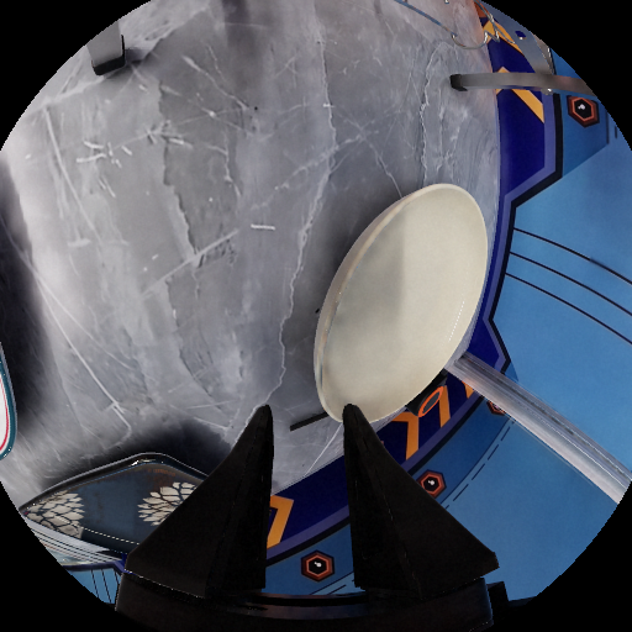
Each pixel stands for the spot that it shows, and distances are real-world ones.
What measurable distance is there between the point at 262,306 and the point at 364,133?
0.362 feet

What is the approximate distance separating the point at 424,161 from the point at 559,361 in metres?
0.367

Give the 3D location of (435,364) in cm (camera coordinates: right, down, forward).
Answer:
(12.7, 5.2, 23.8)

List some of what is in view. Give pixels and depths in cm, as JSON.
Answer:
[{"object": "silver dish rack", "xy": [467, 85], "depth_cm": 10.2}, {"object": "plain cream plate", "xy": [414, 275], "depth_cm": 17.4}]

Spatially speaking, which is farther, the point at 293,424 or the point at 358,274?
the point at 293,424

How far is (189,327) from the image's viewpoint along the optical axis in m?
0.107

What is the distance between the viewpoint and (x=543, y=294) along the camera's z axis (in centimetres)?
24.5

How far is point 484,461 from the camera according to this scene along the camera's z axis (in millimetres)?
271

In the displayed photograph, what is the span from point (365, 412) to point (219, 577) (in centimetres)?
18.9

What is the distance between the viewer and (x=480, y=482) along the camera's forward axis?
24.7 cm

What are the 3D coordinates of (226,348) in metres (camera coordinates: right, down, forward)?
(-0.048, 0.017, 0.124)

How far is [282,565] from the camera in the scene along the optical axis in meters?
0.201

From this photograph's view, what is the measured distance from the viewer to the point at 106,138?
51 millimetres

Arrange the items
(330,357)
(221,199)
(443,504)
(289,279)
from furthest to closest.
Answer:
(443,504) → (330,357) → (289,279) → (221,199)

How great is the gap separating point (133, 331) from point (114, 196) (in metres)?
0.060

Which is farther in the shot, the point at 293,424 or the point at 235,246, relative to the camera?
the point at 293,424

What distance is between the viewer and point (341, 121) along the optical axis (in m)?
0.097

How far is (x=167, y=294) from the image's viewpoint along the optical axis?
0.095m
